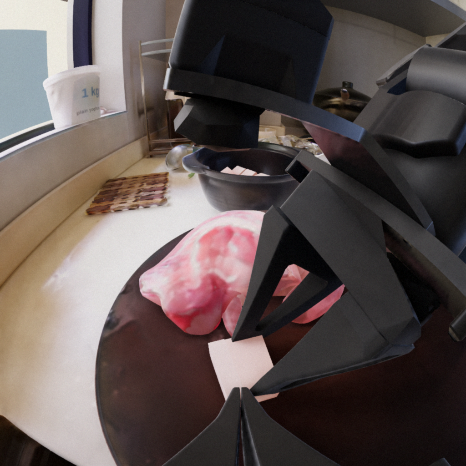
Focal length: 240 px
[request] What is the Euclidean distance from the gripper fingertips to the wooden trivet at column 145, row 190 (meters)?
[reply] 0.387
